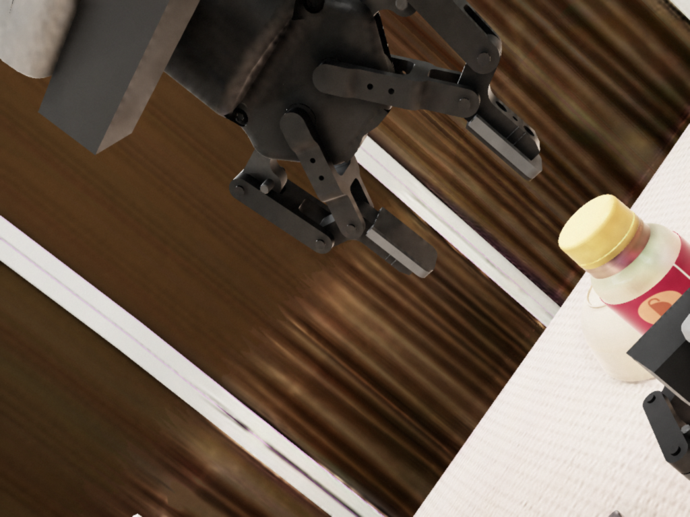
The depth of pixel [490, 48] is 9.0 in.
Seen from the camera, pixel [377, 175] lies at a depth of 41.3 in.
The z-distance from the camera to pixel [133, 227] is 36.4 in.
